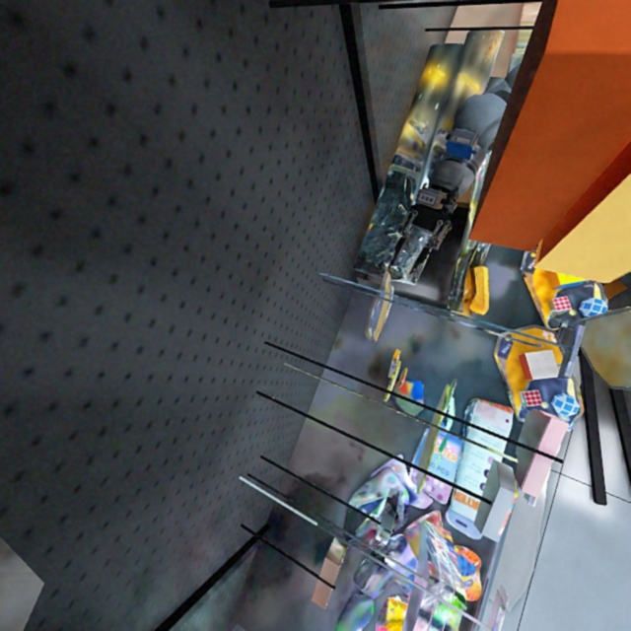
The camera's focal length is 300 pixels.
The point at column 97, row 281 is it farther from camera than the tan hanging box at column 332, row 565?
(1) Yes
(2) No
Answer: (2)
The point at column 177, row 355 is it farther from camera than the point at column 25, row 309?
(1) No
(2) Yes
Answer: (2)
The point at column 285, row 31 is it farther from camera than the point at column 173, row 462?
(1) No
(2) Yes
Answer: (1)
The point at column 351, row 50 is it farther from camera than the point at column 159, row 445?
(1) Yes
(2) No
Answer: (1)
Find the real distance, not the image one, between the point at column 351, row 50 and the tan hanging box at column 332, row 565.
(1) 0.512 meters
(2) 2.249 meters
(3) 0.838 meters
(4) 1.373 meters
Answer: (3)
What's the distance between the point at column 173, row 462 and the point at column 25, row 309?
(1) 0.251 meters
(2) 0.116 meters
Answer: (1)
